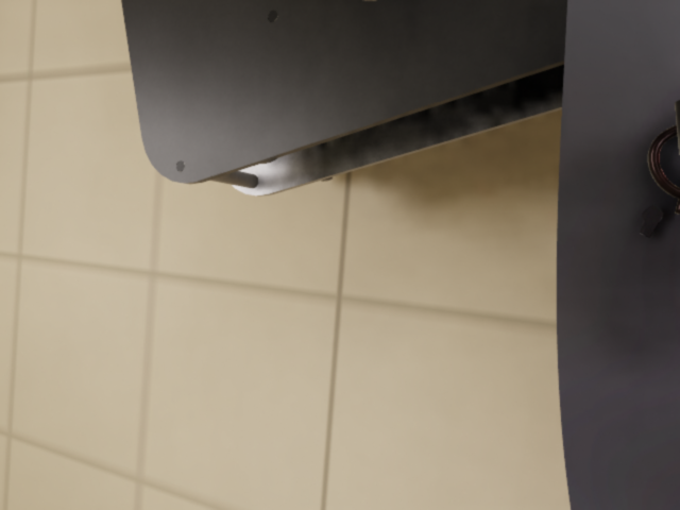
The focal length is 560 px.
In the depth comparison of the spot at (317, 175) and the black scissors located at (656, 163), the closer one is the black scissors located at (656, 163).
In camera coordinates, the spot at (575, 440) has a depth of 22 centimetres.
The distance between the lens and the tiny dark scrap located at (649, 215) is 20 centimetres.
